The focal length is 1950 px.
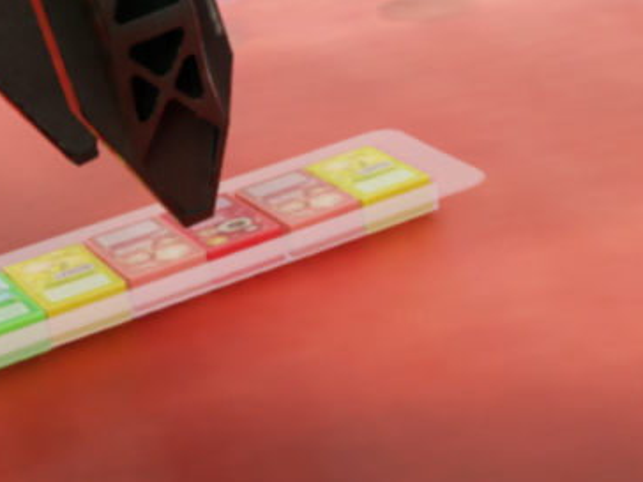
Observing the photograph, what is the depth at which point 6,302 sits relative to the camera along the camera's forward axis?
0.371 metres

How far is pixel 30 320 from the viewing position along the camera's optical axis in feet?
1.195

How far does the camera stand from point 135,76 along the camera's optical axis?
0.336 metres

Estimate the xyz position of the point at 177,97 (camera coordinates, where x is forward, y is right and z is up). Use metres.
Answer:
(0.333, -0.024, 0.024)

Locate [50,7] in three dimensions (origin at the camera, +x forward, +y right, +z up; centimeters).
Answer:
(32.4, -4.5, 3.9)

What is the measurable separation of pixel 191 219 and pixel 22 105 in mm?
65

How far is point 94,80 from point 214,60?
0.071 ft

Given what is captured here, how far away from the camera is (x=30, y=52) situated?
392 mm

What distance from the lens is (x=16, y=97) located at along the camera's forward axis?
39.3 cm

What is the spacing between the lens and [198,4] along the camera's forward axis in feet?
1.096

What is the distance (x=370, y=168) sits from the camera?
406 mm

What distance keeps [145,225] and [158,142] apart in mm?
57

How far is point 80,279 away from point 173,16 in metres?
0.071

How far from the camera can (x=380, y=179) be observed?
15.74 inches

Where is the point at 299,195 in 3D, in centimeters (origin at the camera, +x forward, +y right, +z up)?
(39.8, -0.4, 0.9)

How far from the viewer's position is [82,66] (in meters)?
0.328
